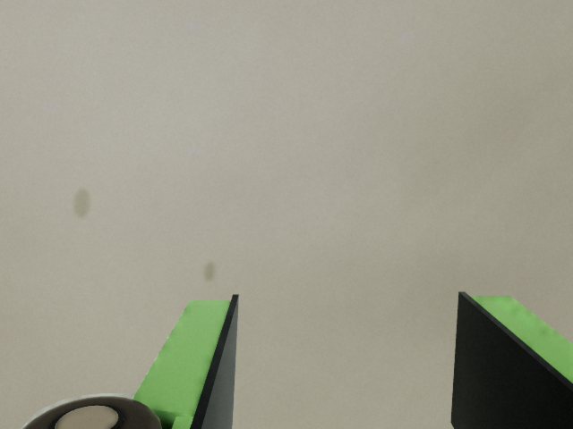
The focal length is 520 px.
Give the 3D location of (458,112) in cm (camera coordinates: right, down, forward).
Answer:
(7.0, -4.2, 21.2)

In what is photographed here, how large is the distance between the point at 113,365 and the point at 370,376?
0.367 ft

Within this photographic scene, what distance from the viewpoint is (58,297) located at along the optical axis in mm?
222

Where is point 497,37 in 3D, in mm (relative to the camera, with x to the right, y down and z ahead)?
(84, -71, 208)

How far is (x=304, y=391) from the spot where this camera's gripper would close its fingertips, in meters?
0.148

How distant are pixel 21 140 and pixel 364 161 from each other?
141mm

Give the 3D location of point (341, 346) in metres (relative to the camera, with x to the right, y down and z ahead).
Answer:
(0.024, 0.057, 0.225)

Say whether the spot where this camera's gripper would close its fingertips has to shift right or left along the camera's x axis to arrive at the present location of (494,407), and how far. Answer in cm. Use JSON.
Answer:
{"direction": "right", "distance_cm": 1.8}

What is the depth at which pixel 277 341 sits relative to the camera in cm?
22.5

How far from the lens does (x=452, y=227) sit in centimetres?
21.8

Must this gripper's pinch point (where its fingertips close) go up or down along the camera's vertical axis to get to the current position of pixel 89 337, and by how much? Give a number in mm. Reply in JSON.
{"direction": "down", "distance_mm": 29}

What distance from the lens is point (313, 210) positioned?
0.712 feet

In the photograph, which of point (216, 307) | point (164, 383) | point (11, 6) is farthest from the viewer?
point (11, 6)

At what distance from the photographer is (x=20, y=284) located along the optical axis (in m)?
0.222

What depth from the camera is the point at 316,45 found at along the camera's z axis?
20.8 centimetres

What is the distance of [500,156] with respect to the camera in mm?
214

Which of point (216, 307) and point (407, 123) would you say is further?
point (407, 123)

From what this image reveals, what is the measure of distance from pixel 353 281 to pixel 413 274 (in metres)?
0.025

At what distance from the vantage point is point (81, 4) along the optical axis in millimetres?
207

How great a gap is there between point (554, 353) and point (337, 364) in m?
0.171

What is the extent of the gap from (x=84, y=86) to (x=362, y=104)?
113 mm

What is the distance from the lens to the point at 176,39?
208 mm

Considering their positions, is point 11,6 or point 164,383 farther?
point 11,6

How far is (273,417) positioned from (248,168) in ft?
0.361

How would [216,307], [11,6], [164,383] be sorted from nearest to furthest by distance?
1. [164,383]
2. [216,307]
3. [11,6]

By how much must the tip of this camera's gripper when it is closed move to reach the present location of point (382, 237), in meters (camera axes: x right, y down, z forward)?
(0.030, -0.015, 0.129)
